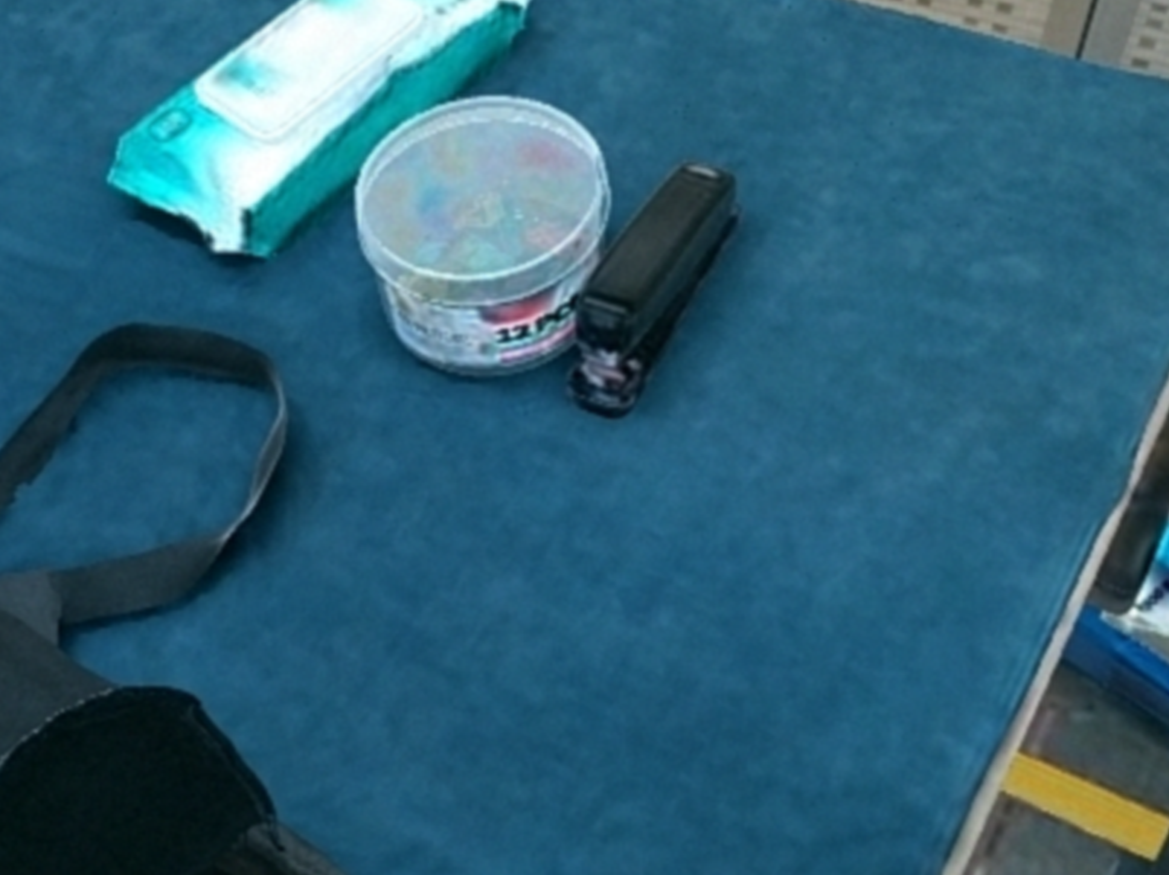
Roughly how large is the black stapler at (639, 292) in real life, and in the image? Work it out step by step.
True span ≈ 12.7 cm
Endpoints: (573, 406), (714, 165)
Span in pixels = √((714 - 573)² + (406 - 165)²) = 279 px
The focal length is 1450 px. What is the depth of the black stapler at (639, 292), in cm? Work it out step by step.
Depth = focal length · true span / span in pixels = 1450 · 12.7 / 279 = 66.0 cm
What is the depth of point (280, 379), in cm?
66.4
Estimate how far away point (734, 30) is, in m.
0.736
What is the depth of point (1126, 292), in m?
0.623
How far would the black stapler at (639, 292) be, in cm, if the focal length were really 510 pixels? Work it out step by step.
Depth = focal length · true span / span in pixels = 510 · 12.7 / 279 = 23.2 cm
